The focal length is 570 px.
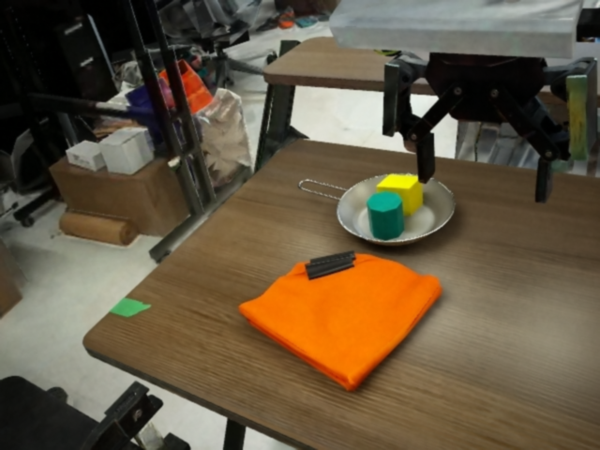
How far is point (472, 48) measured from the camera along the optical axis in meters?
0.294

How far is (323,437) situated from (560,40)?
34.0 centimetres

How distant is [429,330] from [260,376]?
164 mm

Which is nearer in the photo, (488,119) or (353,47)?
(353,47)

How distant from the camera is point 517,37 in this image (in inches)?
10.84

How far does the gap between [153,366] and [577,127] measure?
1.393 feet

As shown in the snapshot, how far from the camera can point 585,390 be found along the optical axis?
45.4cm

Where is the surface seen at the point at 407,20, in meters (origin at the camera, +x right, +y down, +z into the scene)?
(0.057, -0.109, 0.302)

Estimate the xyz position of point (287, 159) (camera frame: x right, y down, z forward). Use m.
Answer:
(-0.019, -0.096, 0.835)

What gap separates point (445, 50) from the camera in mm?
304

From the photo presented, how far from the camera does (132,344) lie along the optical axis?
1.912 feet

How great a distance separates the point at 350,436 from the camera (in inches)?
17.98

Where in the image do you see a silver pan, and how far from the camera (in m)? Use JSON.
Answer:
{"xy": [354, 208], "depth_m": 0.692}

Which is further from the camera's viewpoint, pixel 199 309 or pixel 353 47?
pixel 199 309

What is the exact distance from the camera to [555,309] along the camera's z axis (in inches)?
20.65

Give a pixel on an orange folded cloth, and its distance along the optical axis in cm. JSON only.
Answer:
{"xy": [303, 305], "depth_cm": 56.3}

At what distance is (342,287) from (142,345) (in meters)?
0.214

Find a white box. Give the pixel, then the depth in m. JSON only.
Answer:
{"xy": [127, 157], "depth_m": 1.842}

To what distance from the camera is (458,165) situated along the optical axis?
0.745 m

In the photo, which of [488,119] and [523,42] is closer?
[523,42]
